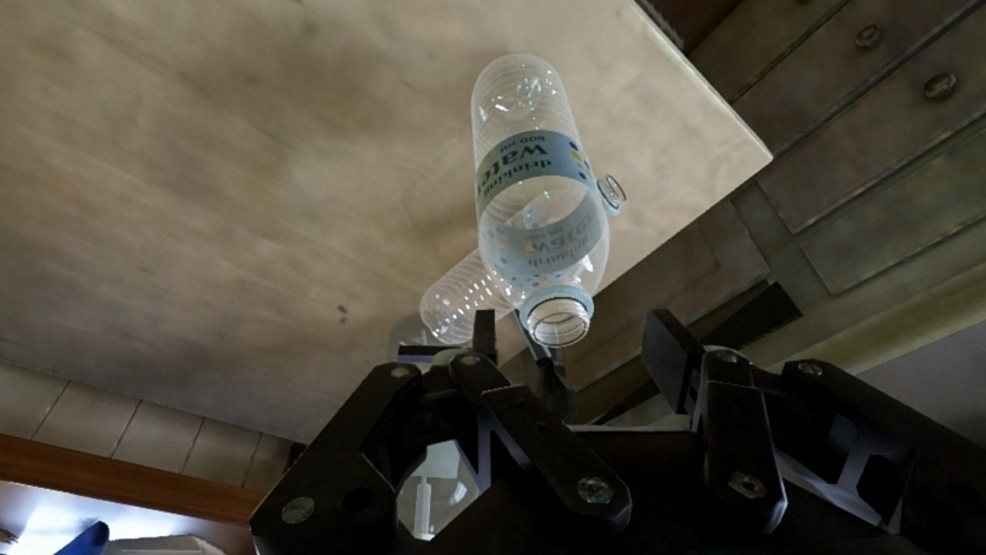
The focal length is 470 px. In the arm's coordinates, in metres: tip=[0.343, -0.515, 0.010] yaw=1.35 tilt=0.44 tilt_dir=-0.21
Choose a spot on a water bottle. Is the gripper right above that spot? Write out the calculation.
Water bottle: pixel (551, 269)
Where the gripper would land: (563, 307)
Offset right in the picture ~ -0.004 m
Offset up in the picture ~ 0.003 m
Picture right, in the arm's axes = (cos(yaw), sin(yaw)) = (cos(1.35), sin(1.35)) = (0.219, 0.976)
Picture up, in the arm's axes = (-sin(yaw), cos(yaw)) = (-0.976, 0.219)
Move = offset right * picture right + offset up * picture up = -0.004 * (0.219, 0.976) + 0.003 * (-0.976, 0.219) = (-0.004, -0.003) m
New position = tip + move = (0.343, -0.515) + (-0.004, -0.003) = (0.339, -0.518) m
Length of the move = sqrt((-0.004)**2 + (-0.003)**2) = 0.005 m
Lined up (within 0.02 m)? 0.005 < 0.02, so yes
